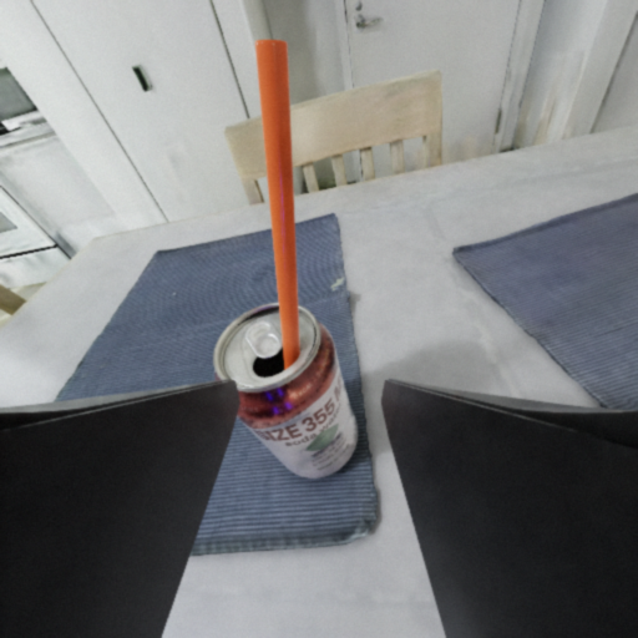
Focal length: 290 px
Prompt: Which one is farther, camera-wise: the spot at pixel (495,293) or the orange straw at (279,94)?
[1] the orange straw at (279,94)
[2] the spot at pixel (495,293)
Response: 2

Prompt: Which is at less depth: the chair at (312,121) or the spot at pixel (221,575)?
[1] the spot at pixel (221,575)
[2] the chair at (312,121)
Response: 1

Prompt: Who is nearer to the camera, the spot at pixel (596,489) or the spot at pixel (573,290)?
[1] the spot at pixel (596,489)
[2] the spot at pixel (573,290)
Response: 1

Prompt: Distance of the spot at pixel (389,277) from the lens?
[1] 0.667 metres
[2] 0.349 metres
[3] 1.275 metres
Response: 2

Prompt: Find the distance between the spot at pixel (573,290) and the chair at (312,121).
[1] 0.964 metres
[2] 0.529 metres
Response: 2

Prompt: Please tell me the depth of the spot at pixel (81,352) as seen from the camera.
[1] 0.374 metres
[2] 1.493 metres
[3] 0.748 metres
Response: 1

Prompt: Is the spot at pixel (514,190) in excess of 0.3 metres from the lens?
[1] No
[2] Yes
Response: 2

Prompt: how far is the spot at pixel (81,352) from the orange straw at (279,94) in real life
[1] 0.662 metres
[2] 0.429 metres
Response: 2

